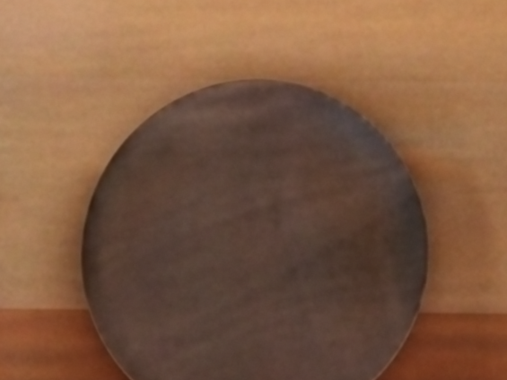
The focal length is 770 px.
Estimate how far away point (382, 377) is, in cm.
8.8
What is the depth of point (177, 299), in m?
0.061
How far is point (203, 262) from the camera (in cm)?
6.2
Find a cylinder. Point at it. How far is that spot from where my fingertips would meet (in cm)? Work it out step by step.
Where the fingertips would meet: pixel (257, 158), depth ≈ 7.5 cm
Cylinder: pixel (245, 324), depth ≈ 6.0 cm
Ahead = object depth - fingertip depth = 6.0 - 7.5 = -1.5 cm
Right of the fingertips ≈ 0.0 cm
Down from the fingertips ≈ 1.2 cm
Straight-line distance = √(ahead² + right² + down²) = √((-1.5)² + 0.0² + 1.2²) = 1.9 cm
